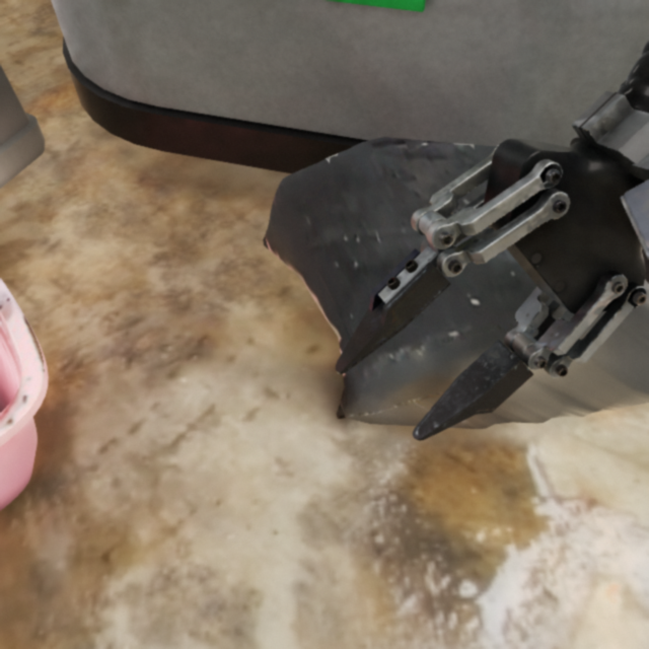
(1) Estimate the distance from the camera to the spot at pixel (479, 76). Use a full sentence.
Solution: The picture puts the spot at pixel (479, 76) at a depth of 48.7 centimetres.
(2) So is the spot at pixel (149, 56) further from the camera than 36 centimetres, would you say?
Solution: Yes.
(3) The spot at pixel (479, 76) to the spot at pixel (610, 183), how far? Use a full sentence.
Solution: Measured in 3D, the distance from the spot at pixel (479, 76) to the spot at pixel (610, 183) is 24.3 centimetres.
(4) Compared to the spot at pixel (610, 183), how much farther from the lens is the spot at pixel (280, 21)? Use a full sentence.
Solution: Seen from the camera, the spot at pixel (280, 21) lies further off than the spot at pixel (610, 183) by about 22.4 centimetres.
